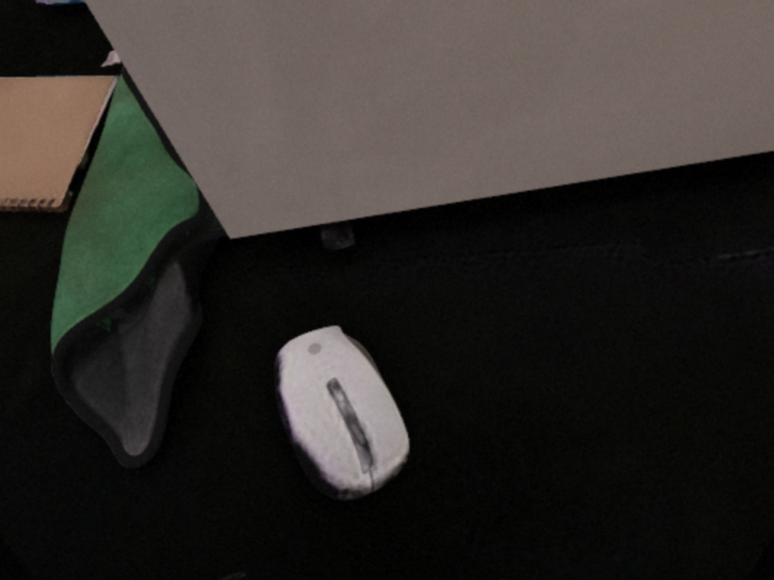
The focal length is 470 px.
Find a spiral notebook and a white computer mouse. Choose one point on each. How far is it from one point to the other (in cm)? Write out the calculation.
Spiral notebook: at (45, 153), depth ~ 39.3 cm
White computer mouse: at (328, 364), depth ~ 25.6 cm
Offset across the image ~ 28.8 cm
Depth offset = 39.3 - 25.6 = 13.7 cm
Straight-line distance = sqrt(offset across the image**2 + depth offset**2) = sqrt(28.8**2 + 13.7**2) = 31.9 cm
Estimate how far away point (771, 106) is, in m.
0.25
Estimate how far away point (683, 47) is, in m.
0.21
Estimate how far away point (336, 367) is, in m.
0.26
